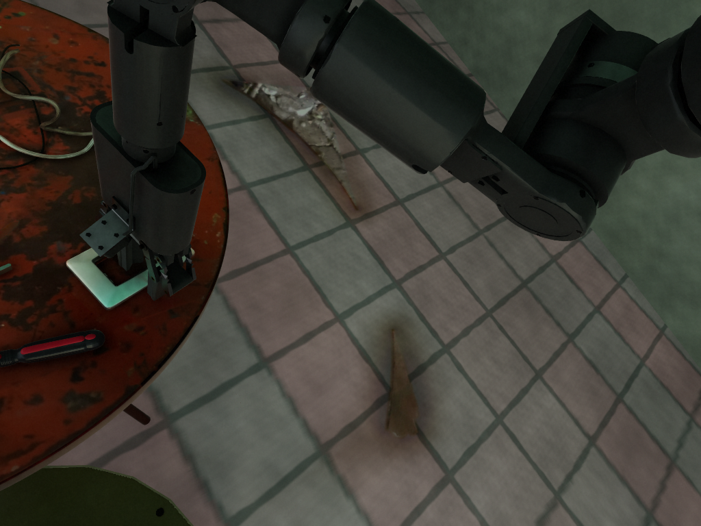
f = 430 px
(1) What's the depth to the long cream cord at (2, 140)?
A: 105.2 cm B: 73.7 cm C: 51.6 cm D: 36.1 cm
Solution: C: 51.6 cm
(2) I'm wondering how far the point at (526, 203) is from the point at (424, 144).
A: 9.0 cm B: 19.1 cm
Solution: A: 9.0 cm
(3) What's the distance from my viewpoint to the point at (483, 167)?
A: 18.9 cm B: 28.1 cm
Solution: B: 28.1 cm
(4) Estimate the distance from the camera to the point at (424, 144).
A: 16.2 cm B: 26.2 cm C: 10.0 cm D: 42.2 cm
Solution: B: 26.2 cm
(5) Which one's nearer, the point at (107, 481) or the point at (609, 110)?
A: the point at (107, 481) B: the point at (609, 110)
Solution: B: the point at (609, 110)
(6) Along the viewing direction, how far away is the point at (424, 101)?
A: 24.9 cm B: 11.1 cm C: 37.3 cm D: 16.6 cm
Solution: A: 24.9 cm
